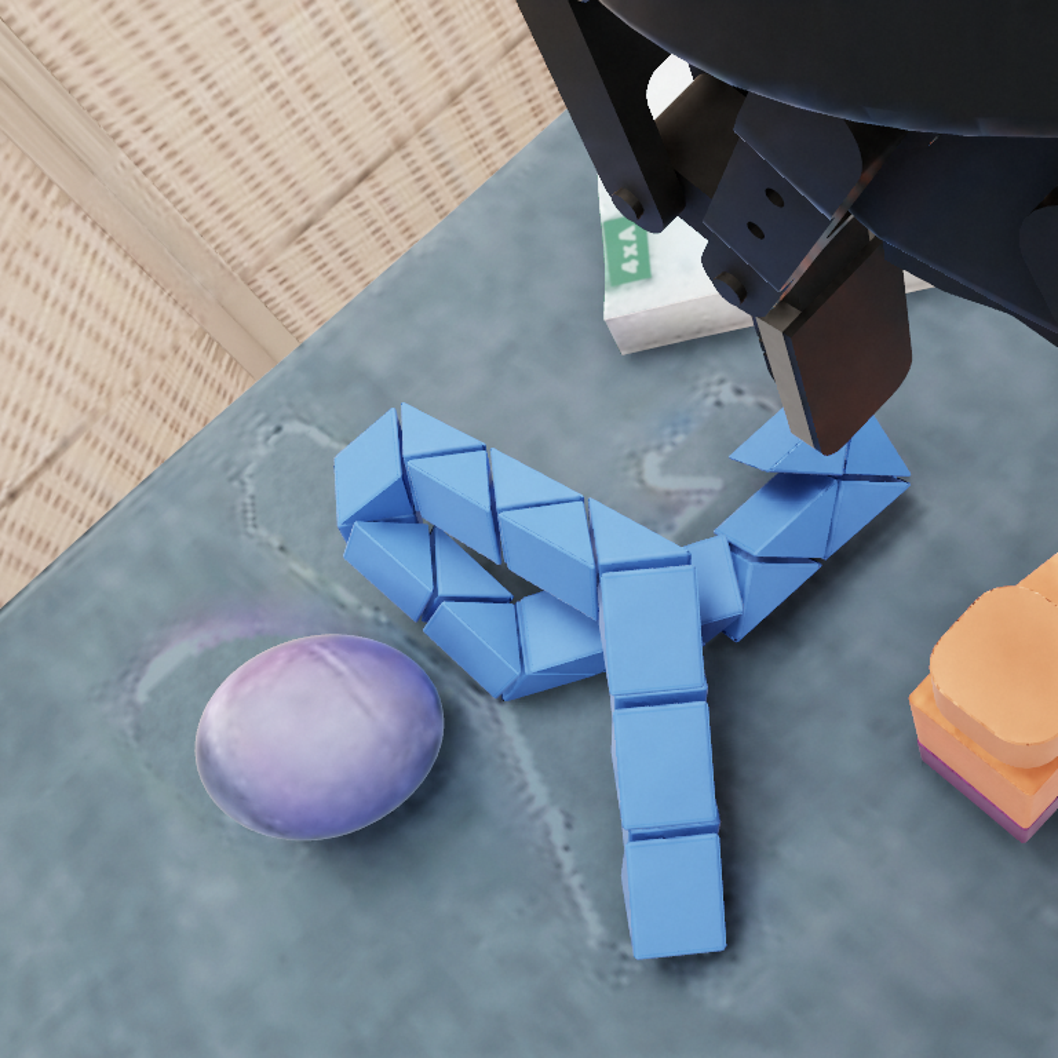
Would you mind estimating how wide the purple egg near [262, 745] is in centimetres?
6.8
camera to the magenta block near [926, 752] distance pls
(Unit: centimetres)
26.9
